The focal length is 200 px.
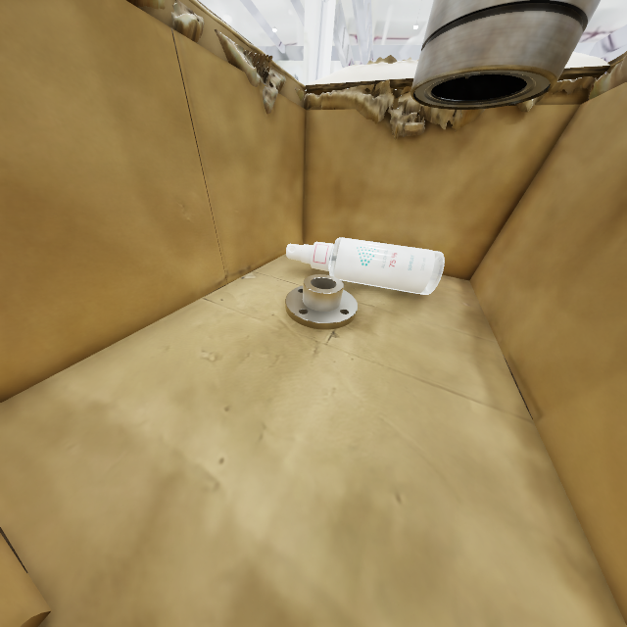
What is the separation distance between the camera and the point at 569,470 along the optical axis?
73mm

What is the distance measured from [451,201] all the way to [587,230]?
119 millimetres

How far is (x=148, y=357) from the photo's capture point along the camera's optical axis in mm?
107

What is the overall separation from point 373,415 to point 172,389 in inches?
3.74

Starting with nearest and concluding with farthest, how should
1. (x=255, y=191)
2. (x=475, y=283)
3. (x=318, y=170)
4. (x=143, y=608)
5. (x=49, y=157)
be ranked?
(x=143, y=608) < (x=49, y=157) < (x=255, y=191) < (x=475, y=283) < (x=318, y=170)

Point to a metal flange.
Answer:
(324,312)

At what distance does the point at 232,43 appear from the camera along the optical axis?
0.413ft

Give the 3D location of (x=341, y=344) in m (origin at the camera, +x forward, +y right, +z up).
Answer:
(0.126, 0.018, -0.020)

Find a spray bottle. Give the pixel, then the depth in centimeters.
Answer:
(410,262), 16.5 centimeters

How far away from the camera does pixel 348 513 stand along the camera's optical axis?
0.063 metres

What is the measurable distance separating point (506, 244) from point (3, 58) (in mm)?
293

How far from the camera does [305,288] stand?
14.1 cm

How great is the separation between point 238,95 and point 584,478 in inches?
10.43

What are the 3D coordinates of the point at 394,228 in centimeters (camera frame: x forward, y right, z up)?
(22.9, 9.5, 9.9)

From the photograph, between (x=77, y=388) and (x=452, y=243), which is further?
(x=452, y=243)

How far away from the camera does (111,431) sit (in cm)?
7.7

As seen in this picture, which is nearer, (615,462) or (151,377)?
(615,462)

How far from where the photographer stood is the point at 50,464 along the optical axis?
0.068m

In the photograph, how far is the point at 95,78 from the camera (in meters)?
0.081
